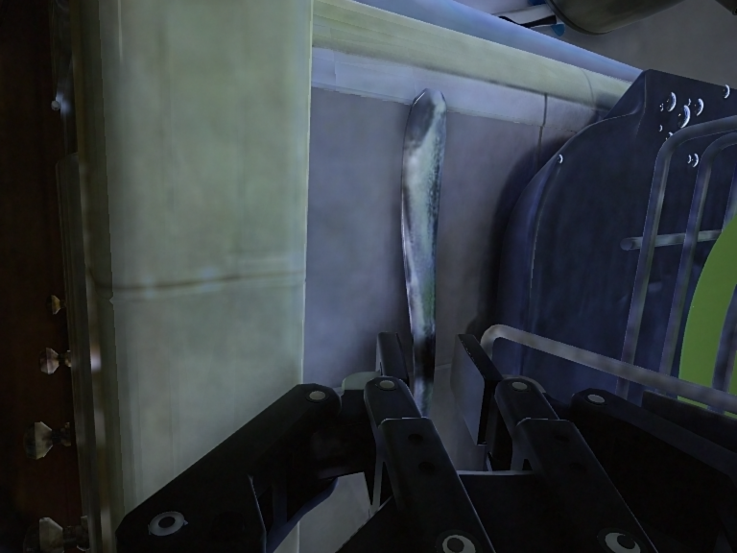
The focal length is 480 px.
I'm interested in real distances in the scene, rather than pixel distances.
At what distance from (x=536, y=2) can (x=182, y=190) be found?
41.4 centimetres

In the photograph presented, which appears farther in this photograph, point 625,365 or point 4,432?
point 4,432

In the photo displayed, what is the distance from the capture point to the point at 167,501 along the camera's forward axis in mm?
83

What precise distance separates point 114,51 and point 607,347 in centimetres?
23.1

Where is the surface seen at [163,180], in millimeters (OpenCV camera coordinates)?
(-48, -22, 112)

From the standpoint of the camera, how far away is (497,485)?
0.314 feet

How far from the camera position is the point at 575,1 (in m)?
0.394

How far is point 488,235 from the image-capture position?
7.74 inches

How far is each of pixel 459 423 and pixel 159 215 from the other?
15.2 centimetres

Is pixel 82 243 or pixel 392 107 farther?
pixel 82 243

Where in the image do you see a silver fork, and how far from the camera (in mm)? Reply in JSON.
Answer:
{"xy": [425, 118], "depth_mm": 163}

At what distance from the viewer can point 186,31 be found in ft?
0.362

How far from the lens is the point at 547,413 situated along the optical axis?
115 mm

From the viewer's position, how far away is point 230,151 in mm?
124

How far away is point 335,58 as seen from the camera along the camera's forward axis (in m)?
0.144

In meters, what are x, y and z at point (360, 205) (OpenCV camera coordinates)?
(-0.003, -0.024, 0.160)

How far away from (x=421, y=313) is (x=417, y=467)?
0.084 m

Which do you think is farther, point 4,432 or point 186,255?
point 4,432

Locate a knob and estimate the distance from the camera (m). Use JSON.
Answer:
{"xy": [39, 434], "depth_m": 0.358}
